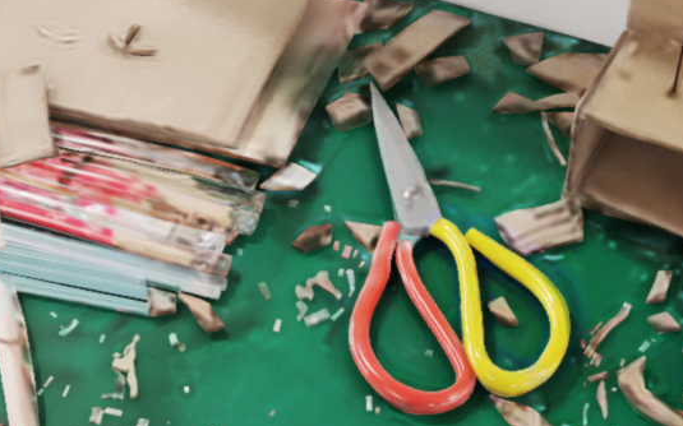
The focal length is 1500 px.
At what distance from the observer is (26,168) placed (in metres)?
0.869

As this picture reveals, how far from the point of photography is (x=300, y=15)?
0.953m

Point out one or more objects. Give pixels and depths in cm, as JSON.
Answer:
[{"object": "cardboard offcut", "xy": [633, 374], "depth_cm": 77.7}, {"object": "cardboard holder model", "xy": [669, 137], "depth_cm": 78.8}, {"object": "pinkish-white cylinder", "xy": [15, 348], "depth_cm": 77.6}]

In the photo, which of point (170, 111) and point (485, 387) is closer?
point (485, 387)

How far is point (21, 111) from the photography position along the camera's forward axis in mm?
886

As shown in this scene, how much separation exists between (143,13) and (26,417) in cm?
30.6

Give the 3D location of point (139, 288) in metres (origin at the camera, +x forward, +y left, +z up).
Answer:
(0.813, 0.108, -0.041)

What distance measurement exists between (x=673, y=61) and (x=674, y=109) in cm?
3.5

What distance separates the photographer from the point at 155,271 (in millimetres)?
823

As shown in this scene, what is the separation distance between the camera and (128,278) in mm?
818

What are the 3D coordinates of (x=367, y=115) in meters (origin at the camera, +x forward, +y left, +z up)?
(0.915, -0.016, 0.060)

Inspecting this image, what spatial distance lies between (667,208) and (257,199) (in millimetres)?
232

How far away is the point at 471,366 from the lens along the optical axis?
2.538ft

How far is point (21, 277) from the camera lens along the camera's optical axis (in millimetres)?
818

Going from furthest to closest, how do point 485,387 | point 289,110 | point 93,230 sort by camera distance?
point 289,110, point 93,230, point 485,387

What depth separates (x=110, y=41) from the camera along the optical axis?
3.058ft

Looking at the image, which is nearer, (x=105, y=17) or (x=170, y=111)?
(x=170, y=111)

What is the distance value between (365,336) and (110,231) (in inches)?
6.27
